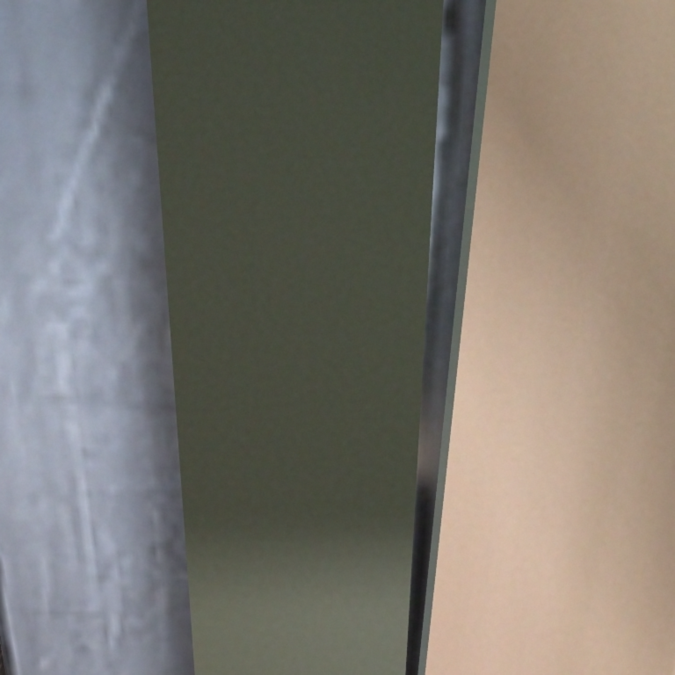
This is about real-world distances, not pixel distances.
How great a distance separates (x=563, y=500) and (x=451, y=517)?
0.033 meters

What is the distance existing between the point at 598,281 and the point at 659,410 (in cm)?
4.3

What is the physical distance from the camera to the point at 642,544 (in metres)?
0.234

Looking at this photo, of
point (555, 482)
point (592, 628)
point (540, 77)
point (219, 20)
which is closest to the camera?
point (219, 20)

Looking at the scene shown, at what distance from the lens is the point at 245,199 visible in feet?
0.141

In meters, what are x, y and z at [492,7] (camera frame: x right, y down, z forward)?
(0.036, -0.077, 0.181)

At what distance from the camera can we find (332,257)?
44mm

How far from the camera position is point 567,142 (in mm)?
190

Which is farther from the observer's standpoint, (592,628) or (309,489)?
(592,628)

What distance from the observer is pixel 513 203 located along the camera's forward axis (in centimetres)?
19.5

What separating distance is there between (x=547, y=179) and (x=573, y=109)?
0.057 feet

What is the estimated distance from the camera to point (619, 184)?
0.194 meters

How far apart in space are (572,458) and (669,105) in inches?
3.85

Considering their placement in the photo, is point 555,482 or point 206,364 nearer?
point 206,364

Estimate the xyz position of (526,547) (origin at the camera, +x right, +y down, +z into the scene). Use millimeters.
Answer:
(57, 63, 234)

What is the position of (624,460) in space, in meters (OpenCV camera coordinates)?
(0.082, 0.035, 0.223)

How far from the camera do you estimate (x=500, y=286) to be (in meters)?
0.203

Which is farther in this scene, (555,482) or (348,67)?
(555,482)

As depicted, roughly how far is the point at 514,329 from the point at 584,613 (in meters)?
0.100

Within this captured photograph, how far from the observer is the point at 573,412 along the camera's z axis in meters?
0.217

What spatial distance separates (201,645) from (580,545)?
0.661 feet

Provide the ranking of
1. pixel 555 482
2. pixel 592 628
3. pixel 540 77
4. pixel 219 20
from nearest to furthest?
pixel 219 20 → pixel 540 77 → pixel 555 482 → pixel 592 628

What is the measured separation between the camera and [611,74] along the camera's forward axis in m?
0.184
